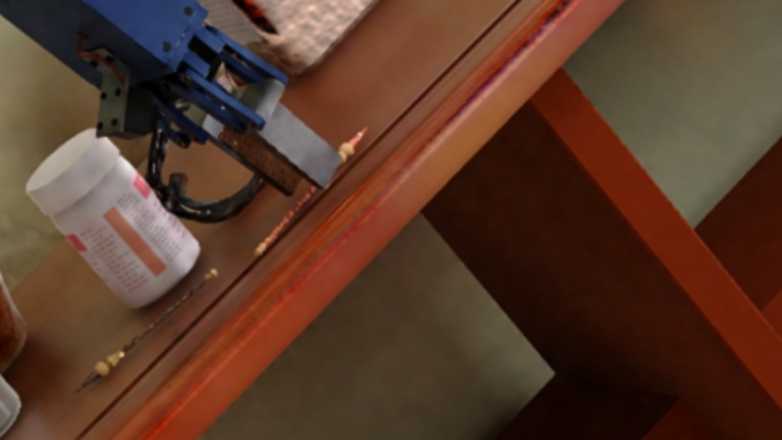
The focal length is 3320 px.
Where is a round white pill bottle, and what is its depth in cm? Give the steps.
Location: (140, 246)
Opposite edges: (89, 190), (172, 287)
Size in the image = √((172 − 89)² + (287 − 190)²) = 128 px
True size ≈ 7.1 cm
Depth = focal length × true size / size in the image = 3320 × 7.1 / 128 = 184.2 cm
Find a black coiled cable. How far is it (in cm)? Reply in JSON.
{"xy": [230, 204], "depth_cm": 184.6}
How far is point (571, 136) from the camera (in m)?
1.87
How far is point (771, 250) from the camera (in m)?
2.12
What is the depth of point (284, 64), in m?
1.98
